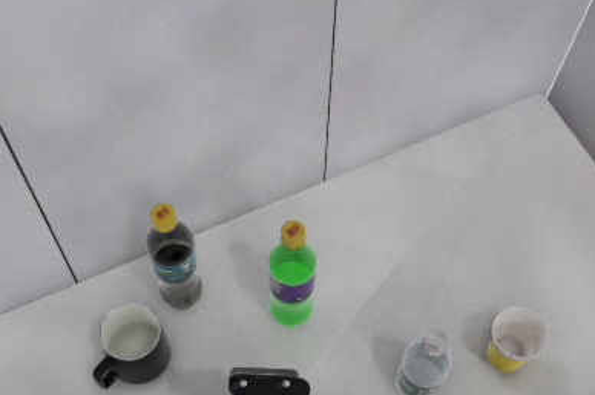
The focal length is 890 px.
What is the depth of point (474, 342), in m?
1.241
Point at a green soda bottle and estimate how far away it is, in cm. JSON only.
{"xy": [299, 265], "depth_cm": 109.6}
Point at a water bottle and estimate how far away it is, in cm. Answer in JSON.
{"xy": [434, 355], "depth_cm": 107.0}
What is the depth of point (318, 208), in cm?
134.8
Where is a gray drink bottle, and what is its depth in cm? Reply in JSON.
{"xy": [180, 271], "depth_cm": 115.5}
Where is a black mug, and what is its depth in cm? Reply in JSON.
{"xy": [143, 360], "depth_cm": 116.7}
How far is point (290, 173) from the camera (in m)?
1.308
